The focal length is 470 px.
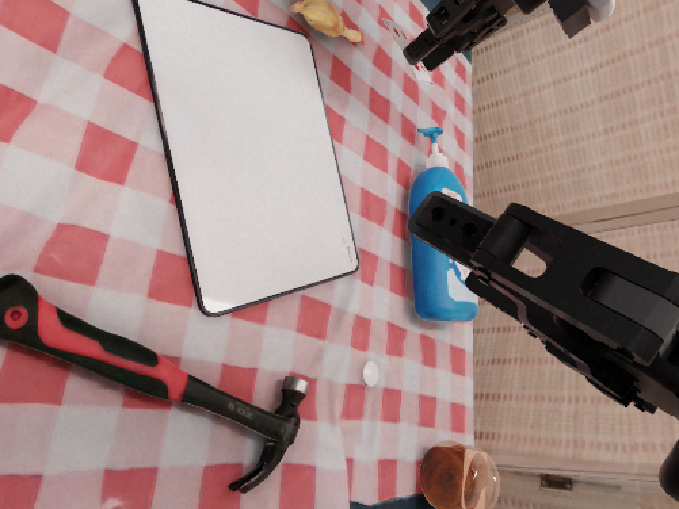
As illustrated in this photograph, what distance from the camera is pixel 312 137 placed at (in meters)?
0.56

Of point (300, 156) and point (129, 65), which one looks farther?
point (300, 156)

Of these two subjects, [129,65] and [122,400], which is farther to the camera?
[129,65]

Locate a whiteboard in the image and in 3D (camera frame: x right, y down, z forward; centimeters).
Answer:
(248, 198), at (-9.1, -5.7, 47.4)

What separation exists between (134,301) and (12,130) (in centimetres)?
14.8

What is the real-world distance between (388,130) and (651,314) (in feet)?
1.98

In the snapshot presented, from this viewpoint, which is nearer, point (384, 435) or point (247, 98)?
point (247, 98)

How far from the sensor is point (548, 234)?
14.6cm

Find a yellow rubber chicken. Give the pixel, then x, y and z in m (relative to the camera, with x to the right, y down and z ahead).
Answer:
(320, 11), at (-0.022, -0.298, 0.561)

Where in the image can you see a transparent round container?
[446, 469]

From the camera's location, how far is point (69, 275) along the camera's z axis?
35.0 centimetres

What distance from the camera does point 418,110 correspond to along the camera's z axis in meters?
0.77

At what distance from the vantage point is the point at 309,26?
0.59 meters

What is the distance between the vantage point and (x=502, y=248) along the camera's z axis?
15.1 centimetres

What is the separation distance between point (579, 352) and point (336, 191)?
0.44 m

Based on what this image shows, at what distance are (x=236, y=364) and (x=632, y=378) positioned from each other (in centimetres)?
34.7

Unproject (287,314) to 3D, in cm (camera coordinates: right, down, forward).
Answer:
(-5.3, 6.2, 49.5)

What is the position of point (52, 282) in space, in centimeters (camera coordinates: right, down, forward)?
(-20.2, 1.9, 34.2)

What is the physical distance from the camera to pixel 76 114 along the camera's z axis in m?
0.37

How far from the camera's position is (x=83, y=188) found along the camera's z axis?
365 mm
